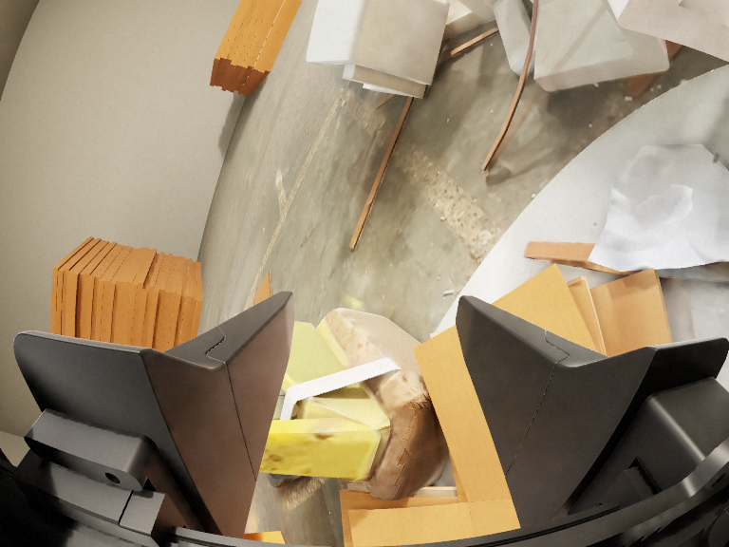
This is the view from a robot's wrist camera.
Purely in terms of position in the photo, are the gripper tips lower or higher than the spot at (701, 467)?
The gripper tips are higher in the photo.
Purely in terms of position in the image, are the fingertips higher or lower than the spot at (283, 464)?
The fingertips are higher in the image.
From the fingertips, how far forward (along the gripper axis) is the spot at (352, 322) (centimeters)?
Still 28.1 centimeters.
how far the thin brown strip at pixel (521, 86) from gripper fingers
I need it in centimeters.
The fingertips are 32.0 centimeters from the thin brown strip at pixel (521, 86).
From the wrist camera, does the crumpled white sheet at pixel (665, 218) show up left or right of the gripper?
For the crumpled white sheet at pixel (665, 218), it's right.
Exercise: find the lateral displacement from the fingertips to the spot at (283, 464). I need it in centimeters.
Should be 7.1 centimeters to the left.
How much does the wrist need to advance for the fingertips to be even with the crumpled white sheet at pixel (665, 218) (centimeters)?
Roughly 7.7 centimeters ahead of the tips.
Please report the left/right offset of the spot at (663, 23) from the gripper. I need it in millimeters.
Maybe 155 millimeters to the right.
